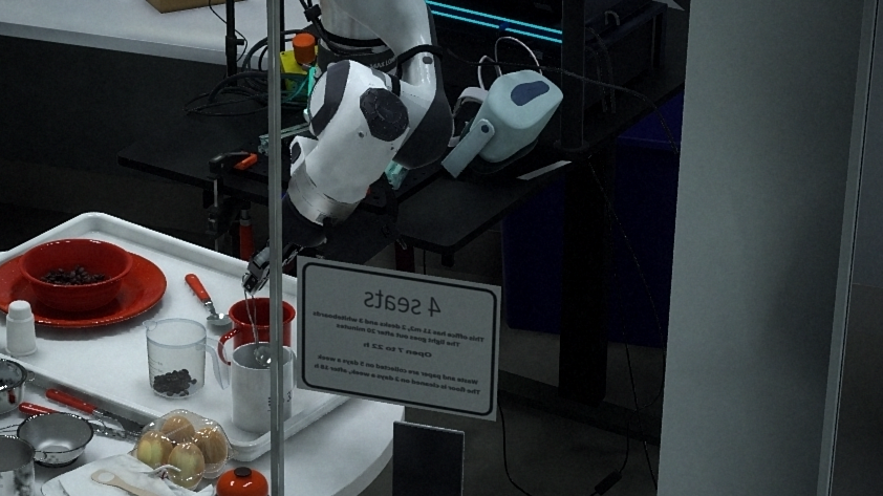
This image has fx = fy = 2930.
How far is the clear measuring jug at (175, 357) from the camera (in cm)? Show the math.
Physical size ≈ 10.7 cm
Endpoints: (147, 360), (225, 352)
Apparent size = √((225 − 147)² + (360 − 352)²) = 78 px
Distance = focal length × physical size / apparent size = 2930 × 10.7 / 78 = 401.9 cm
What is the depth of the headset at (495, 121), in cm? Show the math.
Physical size ≈ 17.7 cm
Endpoints: (469, 167), (526, 70)
Apparent size = √((526 − 469)² + (167 − 70)²) = 113 px
Distance = focal length × physical size / apparent size = 2930 × 17.7 / 113 = 458.9 cm
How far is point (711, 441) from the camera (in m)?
2.858
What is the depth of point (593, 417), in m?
5.351
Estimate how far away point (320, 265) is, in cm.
279.5
